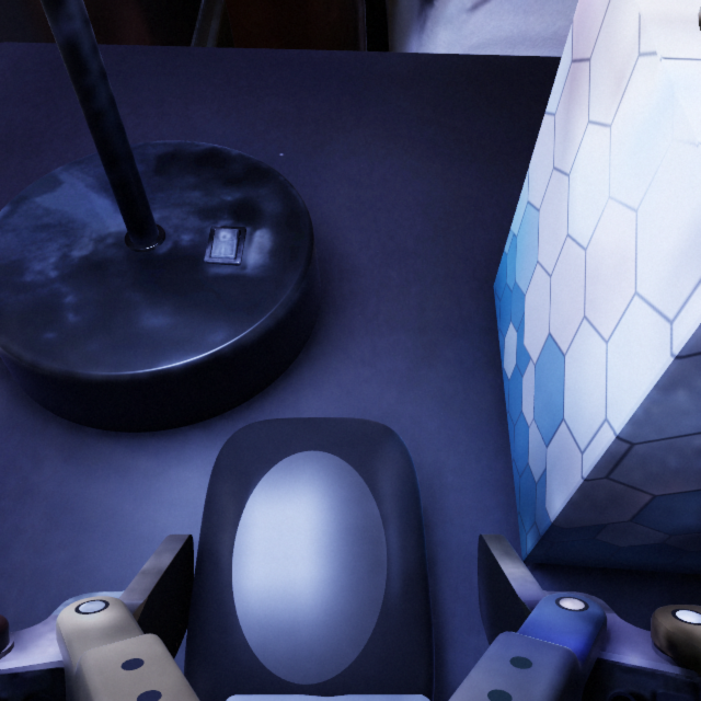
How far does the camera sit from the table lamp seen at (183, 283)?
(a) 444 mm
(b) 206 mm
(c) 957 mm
b
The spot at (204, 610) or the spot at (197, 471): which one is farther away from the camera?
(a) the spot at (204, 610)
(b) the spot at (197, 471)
b
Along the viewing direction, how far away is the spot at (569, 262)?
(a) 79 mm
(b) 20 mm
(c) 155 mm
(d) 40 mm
c
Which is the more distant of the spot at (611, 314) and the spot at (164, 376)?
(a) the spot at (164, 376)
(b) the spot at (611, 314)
a
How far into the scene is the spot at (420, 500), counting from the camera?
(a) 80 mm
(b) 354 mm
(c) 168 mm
c
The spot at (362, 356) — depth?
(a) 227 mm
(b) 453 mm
a
